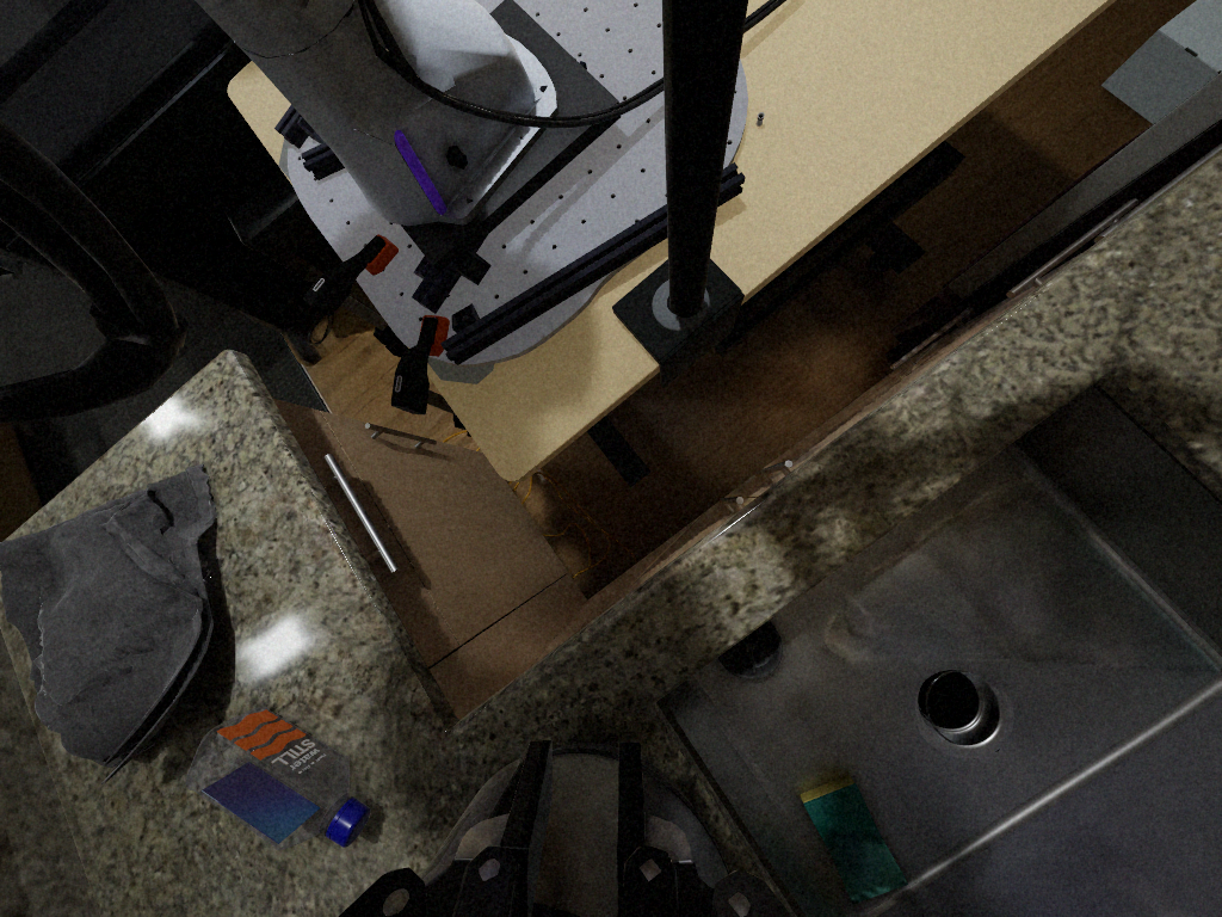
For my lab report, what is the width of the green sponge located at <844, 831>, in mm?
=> Something like 63 mm.
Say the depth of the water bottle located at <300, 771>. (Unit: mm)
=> 383 mm.
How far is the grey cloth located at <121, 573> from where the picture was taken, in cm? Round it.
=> I'd say 45 cm.
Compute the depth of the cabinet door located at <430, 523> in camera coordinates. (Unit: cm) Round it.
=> Close to 71 cm.
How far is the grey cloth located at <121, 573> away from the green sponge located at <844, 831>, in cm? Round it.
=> approx 91 cm
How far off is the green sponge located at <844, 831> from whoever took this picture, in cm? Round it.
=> The camera is 45 cm from the green sponge located at <844, 831>.
